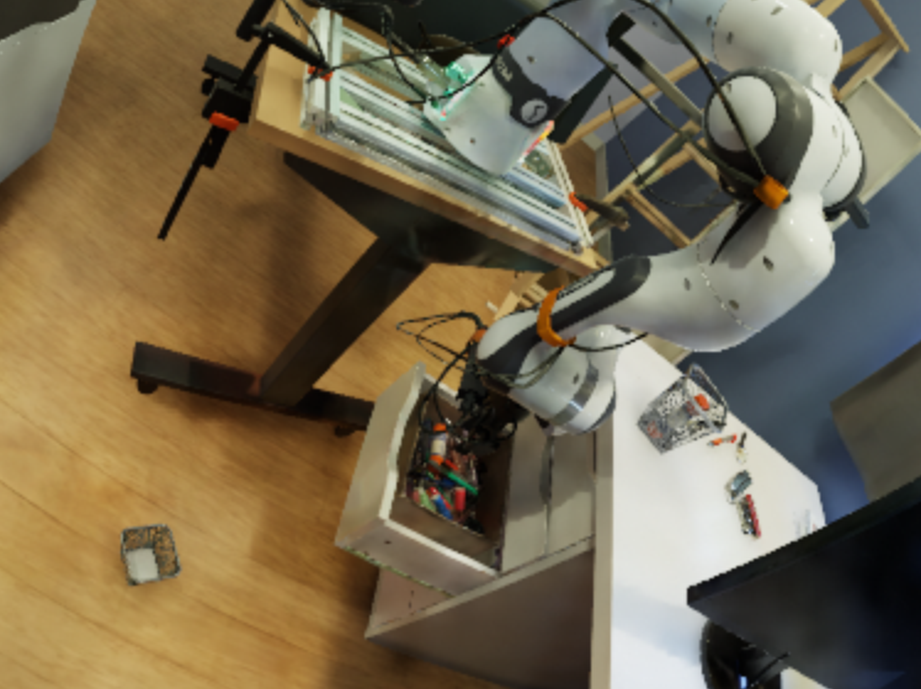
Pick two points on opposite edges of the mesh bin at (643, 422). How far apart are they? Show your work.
True size ~ 9.0 cm
Edge pixels: (664, 391), (701, 437)
Size in the image = sqrt((701 - 664)**2 + (437 - 391)**2) = 59 px
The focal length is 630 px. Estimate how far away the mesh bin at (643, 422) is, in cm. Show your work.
Depth = focal length * true size / size in the image = 630 * 9.0 / 59 = 96.1 cm
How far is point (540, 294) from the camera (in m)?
2.422
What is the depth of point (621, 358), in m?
1.041
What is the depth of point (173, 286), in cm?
131.1
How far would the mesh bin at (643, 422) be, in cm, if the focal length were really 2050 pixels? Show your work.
Depth = focal length * true size / size in the image = 2050 * 9.0 / 59 = 312.7 cm
